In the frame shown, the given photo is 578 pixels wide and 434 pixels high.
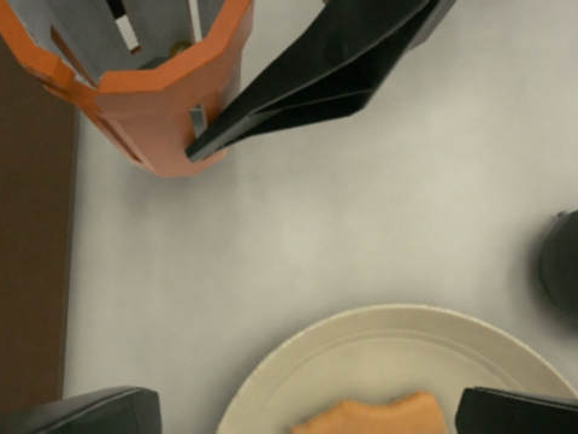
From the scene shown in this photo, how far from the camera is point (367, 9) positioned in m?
0.13

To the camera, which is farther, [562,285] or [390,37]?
[562,285]

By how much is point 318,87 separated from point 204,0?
0.06m

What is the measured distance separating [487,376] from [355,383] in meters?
0.07

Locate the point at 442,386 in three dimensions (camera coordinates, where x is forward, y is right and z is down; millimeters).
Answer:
(263, 84, 93)

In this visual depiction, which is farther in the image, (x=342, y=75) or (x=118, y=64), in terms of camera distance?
(x=118, y=64)

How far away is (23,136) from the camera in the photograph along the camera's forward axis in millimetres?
282

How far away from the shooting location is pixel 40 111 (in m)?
0.29

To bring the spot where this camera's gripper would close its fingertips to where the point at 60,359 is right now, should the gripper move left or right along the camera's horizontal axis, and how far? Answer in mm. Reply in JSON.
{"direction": "left", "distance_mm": 132}

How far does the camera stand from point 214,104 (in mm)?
167

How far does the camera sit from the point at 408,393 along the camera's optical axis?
0.858 feet

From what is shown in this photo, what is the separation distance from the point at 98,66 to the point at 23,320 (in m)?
0.15

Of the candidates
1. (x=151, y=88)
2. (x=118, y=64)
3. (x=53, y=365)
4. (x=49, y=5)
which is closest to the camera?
(x=151, y=88)

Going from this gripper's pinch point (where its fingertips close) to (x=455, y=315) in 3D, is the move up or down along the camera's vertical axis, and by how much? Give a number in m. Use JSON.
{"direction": "down", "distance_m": 0.020}

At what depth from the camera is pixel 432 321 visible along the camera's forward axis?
10.02 inches

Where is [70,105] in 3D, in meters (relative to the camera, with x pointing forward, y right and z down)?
(0.288, -0.140, -0.071)

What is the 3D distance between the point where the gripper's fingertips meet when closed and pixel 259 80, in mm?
106

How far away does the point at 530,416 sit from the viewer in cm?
7.4

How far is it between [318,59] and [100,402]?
12.1cm

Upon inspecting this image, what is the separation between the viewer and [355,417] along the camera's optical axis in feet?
0.80

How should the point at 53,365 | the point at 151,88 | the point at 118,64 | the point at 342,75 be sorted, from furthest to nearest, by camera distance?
the point at 53,365
the point at 118,64
the point at 342,75
the point at 151,88

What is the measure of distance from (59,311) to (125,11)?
0.17 m

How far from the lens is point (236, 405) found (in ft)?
0.76

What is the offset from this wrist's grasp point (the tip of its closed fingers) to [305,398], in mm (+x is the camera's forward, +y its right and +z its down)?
(166, 5, 70)

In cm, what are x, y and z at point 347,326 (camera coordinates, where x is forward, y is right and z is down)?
(25.3, 3.1, 5.8)

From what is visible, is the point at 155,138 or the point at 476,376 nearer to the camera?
the point at 155,138
